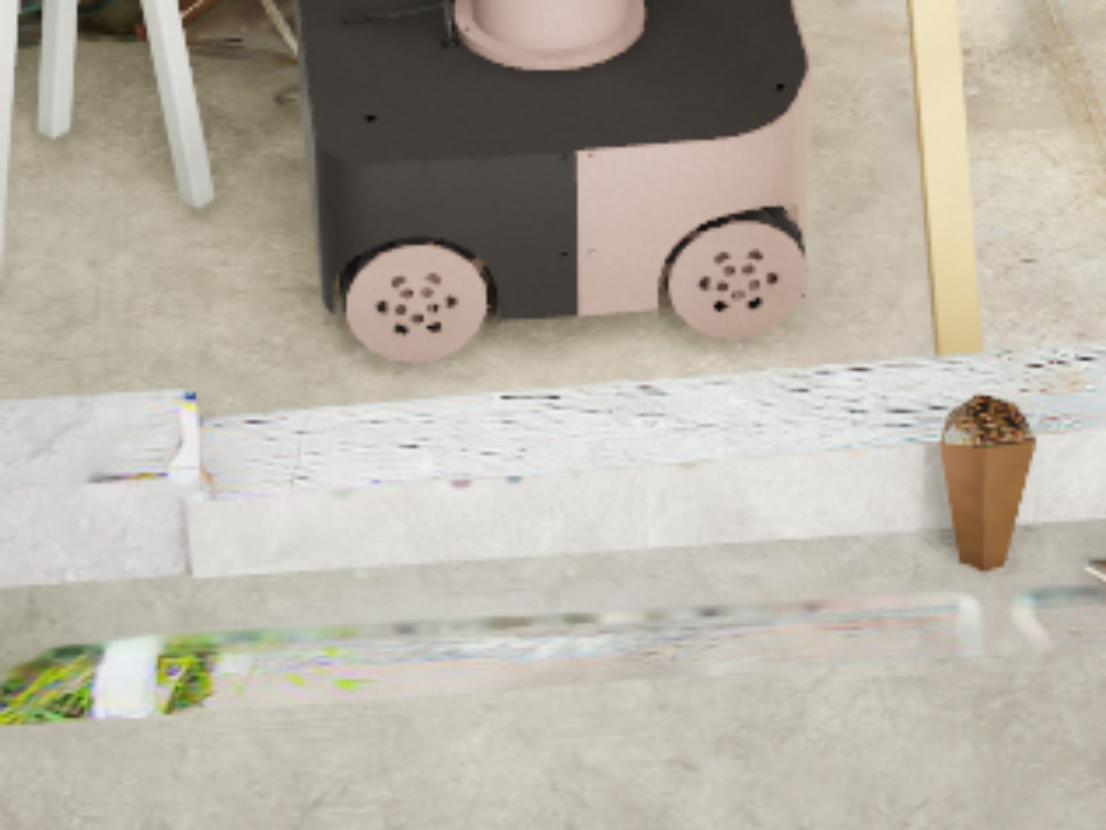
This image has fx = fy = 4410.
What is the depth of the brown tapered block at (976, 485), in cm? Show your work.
Physical size ≈ 13.2 cm
Endpoints: (959, 557), (998, 400)
Size in the image = √((998 - 959)² + (557 - 400)²) = 162 px
Depth = focal length × physical size / size in the image = 4410 × 13.2 / 162 = 359.3 cm
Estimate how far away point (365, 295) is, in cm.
427.8
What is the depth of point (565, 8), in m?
4.33
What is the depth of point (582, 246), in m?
4.28
